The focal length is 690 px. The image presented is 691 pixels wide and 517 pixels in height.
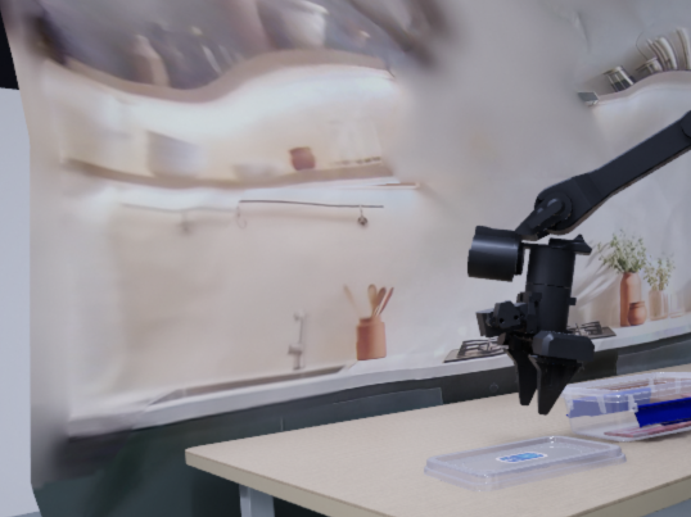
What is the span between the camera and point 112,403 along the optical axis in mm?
1212

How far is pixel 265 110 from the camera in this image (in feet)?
4.733

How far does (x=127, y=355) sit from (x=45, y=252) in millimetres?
225

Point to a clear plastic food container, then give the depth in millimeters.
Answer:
(614, 411), 891 millimeters

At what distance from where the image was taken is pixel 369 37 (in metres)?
1.566

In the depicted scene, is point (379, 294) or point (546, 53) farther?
point (546, 53)

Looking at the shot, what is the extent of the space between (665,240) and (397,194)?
0.824 m

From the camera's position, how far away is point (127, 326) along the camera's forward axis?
1243 mm

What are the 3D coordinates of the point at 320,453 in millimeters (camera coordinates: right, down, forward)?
(-37, 294, 1038)

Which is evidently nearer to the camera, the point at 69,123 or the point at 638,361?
the point at 69,123

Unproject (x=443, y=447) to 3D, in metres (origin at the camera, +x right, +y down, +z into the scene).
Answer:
(0.142, 0.273, 0.989)

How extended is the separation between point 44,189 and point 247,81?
45.3 cm

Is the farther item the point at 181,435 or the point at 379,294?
the point at 379,294

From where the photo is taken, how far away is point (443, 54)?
64.45 inches

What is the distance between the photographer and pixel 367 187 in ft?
4.933

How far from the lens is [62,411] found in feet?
3.875

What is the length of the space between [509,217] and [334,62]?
0.535 metres

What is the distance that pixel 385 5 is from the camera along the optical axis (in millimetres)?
1604

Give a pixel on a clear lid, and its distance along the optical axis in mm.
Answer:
(495, 474), 714 mm
